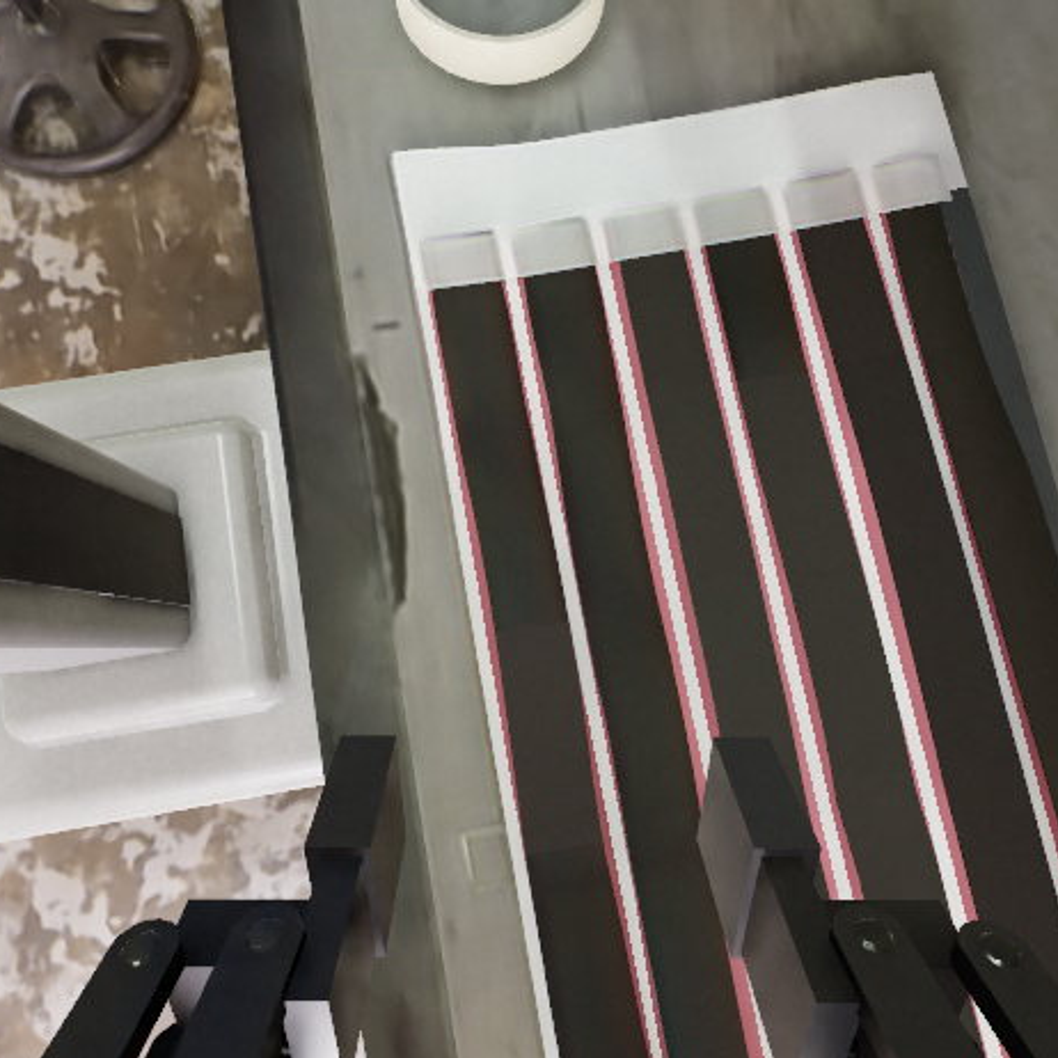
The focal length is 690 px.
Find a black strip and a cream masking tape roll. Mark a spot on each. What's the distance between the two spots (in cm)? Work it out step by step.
Black strip: pixel (589, 1015), depth ≈ 22.0 cm
Cream masking tape roll: pixel (546, 60), depth ≈ 26.8 cm
Offset across the image ≈ 33.6 cm
Depth offset = 26.8 - 22.0 = 4.8 cm
Straight-line distance = √(offset across the image² + depth offset²) = √(33.6² + 4.8²) = 33.9 cm
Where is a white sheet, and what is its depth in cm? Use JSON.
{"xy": [917, 159], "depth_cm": 26.6}
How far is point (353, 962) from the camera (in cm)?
6.8
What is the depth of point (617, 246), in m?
0.259
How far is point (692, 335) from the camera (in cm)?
25.4
